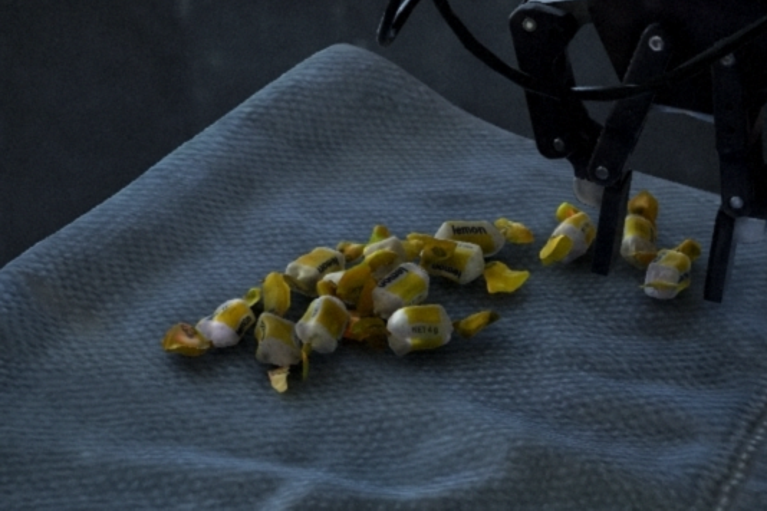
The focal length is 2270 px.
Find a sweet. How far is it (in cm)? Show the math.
Location: (674, 270)
Opposite edges: (652, 261), (689, 275)
Size in the image = √((689 − 652)² + (275 − 261)²) = 40 px
Actual size ≈ 1.6 cm
Depth = focal length × actual size ÷ size in the image = 2270 × 1.6 ÷ 40 = 90.8 cm
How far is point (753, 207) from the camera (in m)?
0.831
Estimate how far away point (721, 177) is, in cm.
82.4
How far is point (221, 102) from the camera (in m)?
1.010
